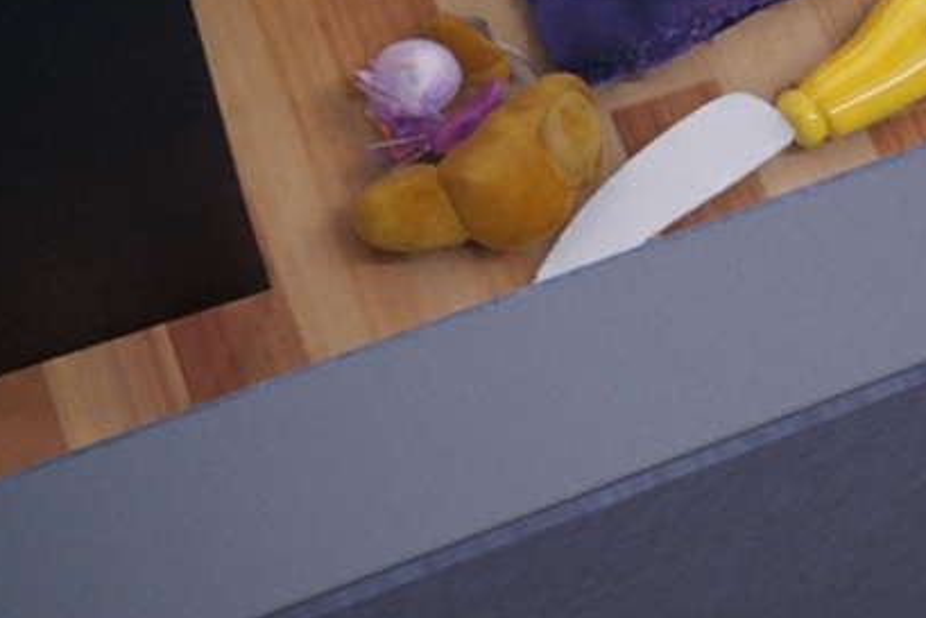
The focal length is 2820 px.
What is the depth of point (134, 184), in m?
0.584
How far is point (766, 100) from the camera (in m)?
0.706
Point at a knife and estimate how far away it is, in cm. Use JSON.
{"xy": [680, 161], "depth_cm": 69.0}
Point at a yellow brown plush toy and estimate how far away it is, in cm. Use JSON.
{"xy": [508, 184], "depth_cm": 66.0}
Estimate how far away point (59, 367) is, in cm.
65.7
